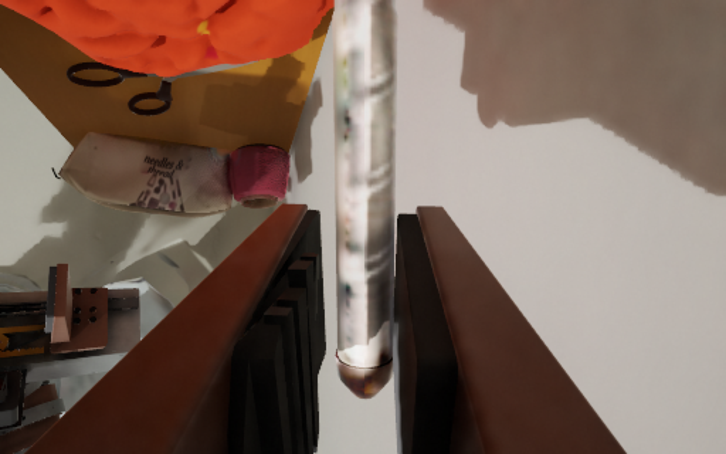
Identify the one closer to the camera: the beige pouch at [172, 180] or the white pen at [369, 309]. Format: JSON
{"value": "white pen"}

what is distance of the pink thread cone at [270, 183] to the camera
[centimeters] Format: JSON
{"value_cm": 59.1}

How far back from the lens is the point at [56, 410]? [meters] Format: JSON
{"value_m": 0.380}

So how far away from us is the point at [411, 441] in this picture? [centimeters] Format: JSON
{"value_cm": 3.2}

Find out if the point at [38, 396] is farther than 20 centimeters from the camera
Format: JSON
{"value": true}

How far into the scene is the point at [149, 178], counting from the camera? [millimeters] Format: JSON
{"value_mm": 545}

